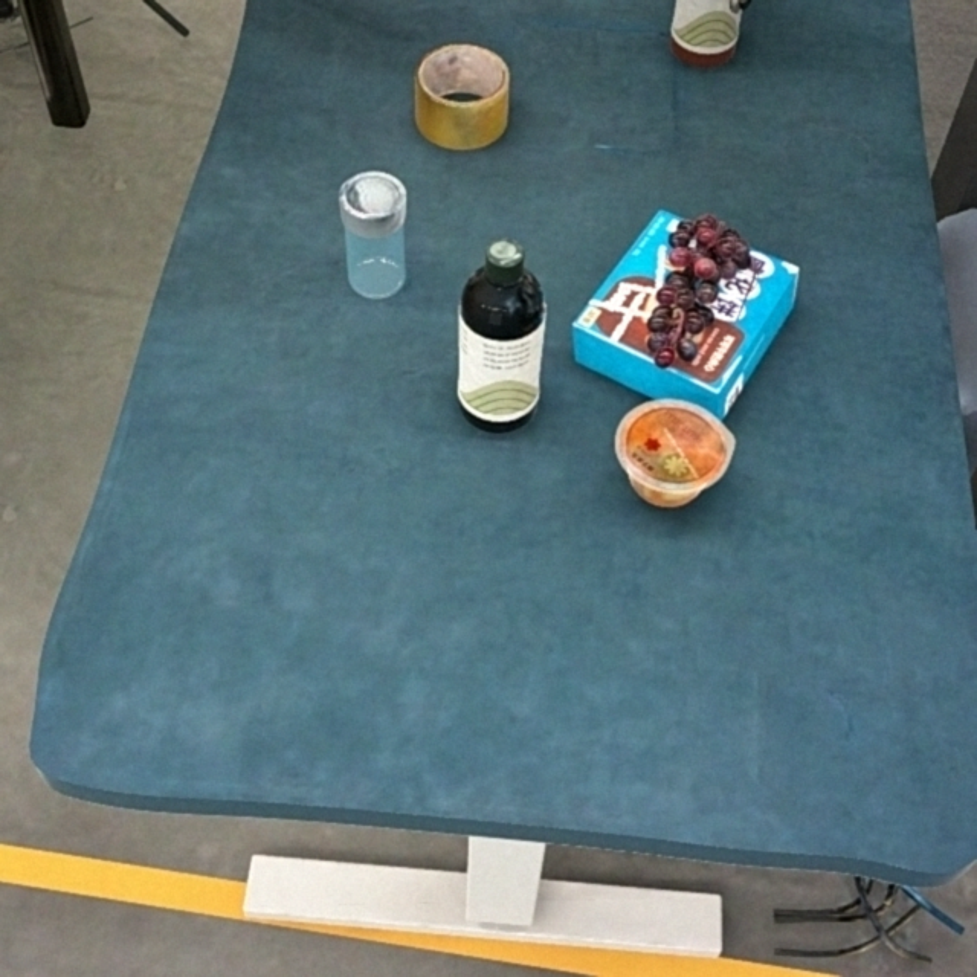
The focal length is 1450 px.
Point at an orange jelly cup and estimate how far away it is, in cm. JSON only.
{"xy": [696, 443], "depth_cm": 114.4}
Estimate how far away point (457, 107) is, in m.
1.363
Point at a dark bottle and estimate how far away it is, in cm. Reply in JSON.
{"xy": [503, 342], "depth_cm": 111.2}
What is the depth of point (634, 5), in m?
1.540
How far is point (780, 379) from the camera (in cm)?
125.5
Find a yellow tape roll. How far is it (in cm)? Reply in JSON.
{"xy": [444, 113], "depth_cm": 137.3}
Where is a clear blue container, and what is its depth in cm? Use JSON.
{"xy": [368, 258], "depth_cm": 125.0}
